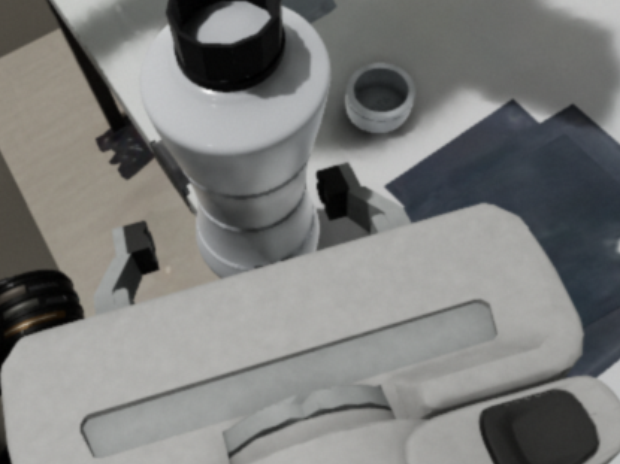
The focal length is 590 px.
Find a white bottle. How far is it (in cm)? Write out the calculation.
Location: (245, 88)
Opposite edges: (164, 144), (330, 81)
Span in the image = √((330 − 164)² + (144 − 81)²) = 178 px
Actual span ≈ 5.9 cm
Depth = focal length × actual span / span in the image = 590 × 5.9 / 178 = 19.6 cm
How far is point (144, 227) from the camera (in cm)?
25.4
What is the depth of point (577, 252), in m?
0.321
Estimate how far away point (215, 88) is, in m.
0.185
